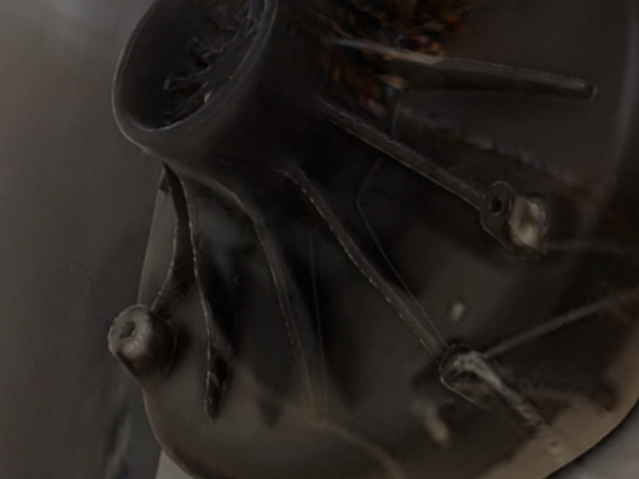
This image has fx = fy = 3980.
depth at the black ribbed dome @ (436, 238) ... 561 millimeters
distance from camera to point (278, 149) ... 563 millimeters
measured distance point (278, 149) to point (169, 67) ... 31 millimeters
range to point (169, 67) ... 586 millimeters
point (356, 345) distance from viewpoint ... 565 millimeters
